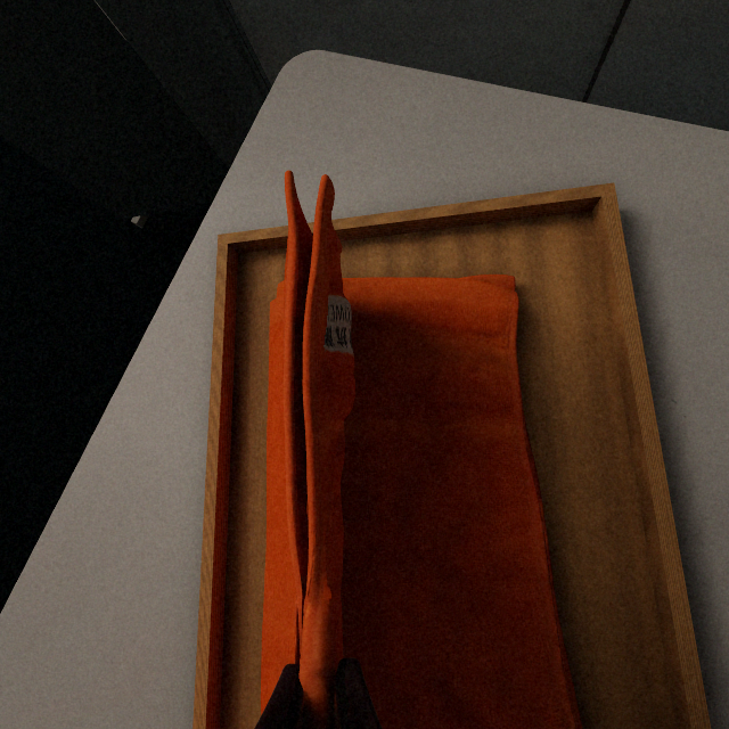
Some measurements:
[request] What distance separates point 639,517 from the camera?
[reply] Roughly 0.246 meters.
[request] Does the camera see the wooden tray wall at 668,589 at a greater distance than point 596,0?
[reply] No.
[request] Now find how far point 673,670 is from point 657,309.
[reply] Roughly 0.191 meters.
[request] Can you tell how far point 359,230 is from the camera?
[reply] Roughly 0.292 meters.
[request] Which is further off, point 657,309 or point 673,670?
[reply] Point 657,309.
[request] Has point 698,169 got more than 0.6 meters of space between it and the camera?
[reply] No.
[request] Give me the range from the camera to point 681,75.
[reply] Roughly 0.391 meters.
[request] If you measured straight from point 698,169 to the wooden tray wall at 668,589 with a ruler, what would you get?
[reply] Roughly 0.250 meters.
